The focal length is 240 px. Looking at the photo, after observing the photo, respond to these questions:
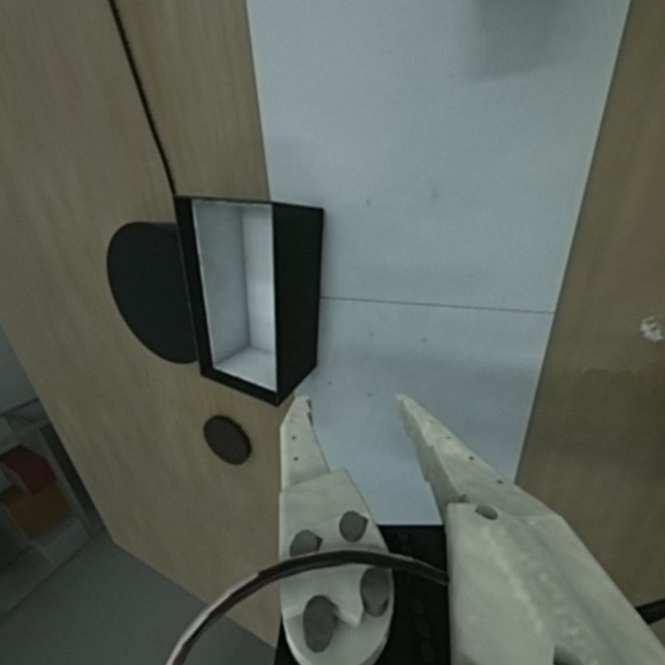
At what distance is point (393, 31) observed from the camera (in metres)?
0.126

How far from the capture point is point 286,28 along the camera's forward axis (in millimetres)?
145

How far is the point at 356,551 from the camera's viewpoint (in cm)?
4.5

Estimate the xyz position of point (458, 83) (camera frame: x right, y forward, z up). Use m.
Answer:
(0.074, 0.124, 0.146)

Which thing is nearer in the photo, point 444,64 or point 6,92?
point 444,64

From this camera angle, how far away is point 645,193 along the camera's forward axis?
0.115 metres

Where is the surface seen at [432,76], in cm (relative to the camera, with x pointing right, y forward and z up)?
(6.0, 12.7, 15.3)

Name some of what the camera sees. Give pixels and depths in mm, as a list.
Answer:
- black box (276, 270): 150 mm
- black cord (129, 61): 197 mm

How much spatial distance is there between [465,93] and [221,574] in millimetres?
834

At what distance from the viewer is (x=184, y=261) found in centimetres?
18.1

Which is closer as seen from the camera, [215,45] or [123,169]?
[215,45]

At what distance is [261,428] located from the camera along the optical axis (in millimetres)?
330

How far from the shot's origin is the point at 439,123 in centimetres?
13.5

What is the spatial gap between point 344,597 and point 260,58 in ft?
0.895

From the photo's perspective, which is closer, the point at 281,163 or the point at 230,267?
the point at 281,163

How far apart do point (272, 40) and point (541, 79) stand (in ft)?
0.563

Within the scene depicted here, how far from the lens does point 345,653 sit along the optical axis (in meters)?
0.042

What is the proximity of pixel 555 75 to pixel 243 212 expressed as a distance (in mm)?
222
